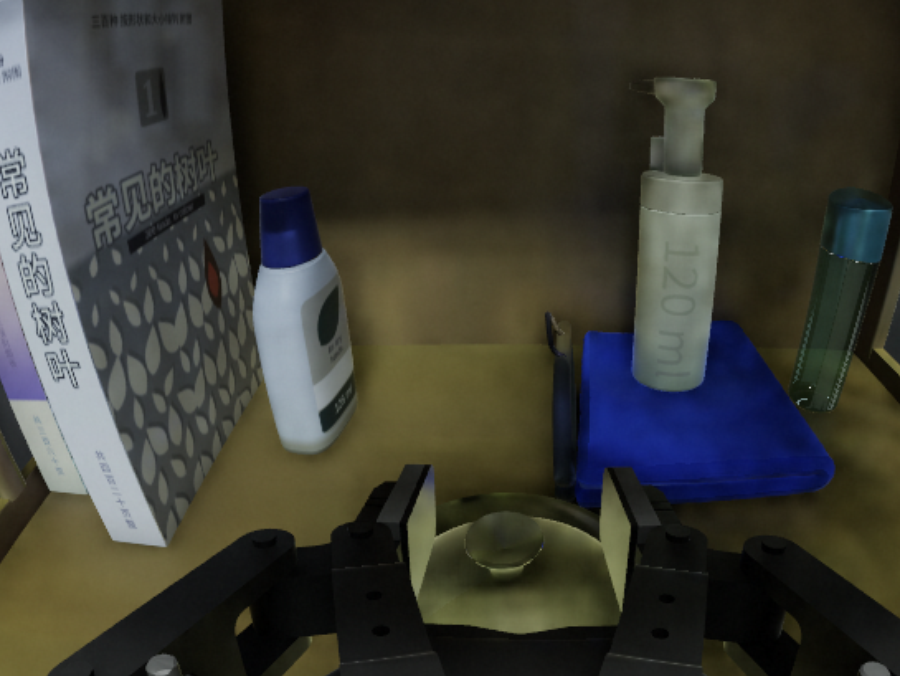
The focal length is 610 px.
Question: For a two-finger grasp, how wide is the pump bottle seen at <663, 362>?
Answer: I'd say 0.045 m.

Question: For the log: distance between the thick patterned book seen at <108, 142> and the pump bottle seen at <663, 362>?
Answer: It comes to 0.305 m.

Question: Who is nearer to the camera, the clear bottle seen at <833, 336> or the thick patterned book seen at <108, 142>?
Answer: The thick patterned book is the nearer one.

